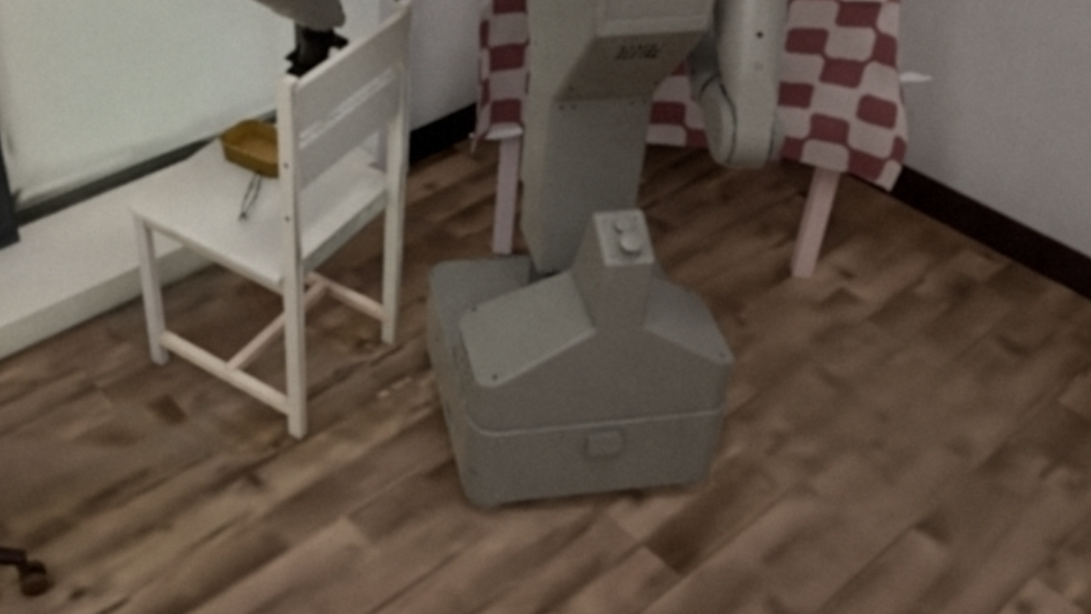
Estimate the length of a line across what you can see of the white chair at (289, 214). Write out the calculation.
Actual size ≈ 56.4 cm
Opposite edges: (127, 208), (403, 219)
Apparent size = sqrt((403 - 127)^2 + (219 - 208)^2) = 276 px
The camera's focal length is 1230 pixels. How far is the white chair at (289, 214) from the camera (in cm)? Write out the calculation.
Depth = focal length * actual size / apparent size = 1230 * 56.4 / 276 = 251.3 cm
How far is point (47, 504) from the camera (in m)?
2.394
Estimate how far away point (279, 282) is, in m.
2.296
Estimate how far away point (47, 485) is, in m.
2.433
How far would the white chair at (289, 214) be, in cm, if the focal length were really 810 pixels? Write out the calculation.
Depth = focal length * actual size / apparent size = 810 * 56.4 / 276 = 165.5 cm
